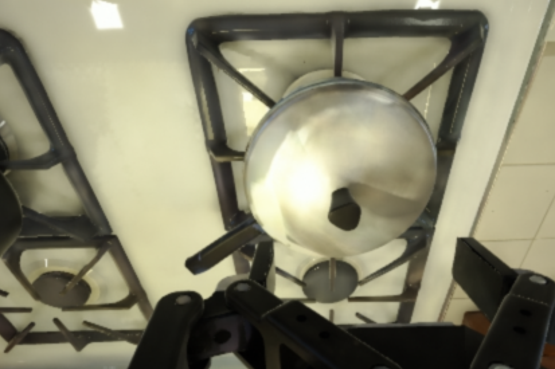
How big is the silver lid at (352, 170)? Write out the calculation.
Actual span ~ 15.4 cm
Endpoints: (243, 170), (436, 170)
Span in pixels = 436 - 243 = 193 px
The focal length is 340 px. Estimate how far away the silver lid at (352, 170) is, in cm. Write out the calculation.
Depth = focal length * actual span / span in pixels = 340 * 15.4 / 193 = 27.1 cm
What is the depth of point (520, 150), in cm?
35.5
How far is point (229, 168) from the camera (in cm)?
36.9
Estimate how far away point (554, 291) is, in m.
0.107
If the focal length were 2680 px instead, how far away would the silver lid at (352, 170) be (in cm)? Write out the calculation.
Depth = focal length * actual span / span in pixels = 2680 * 15.4 / 193 = 213.8 cm
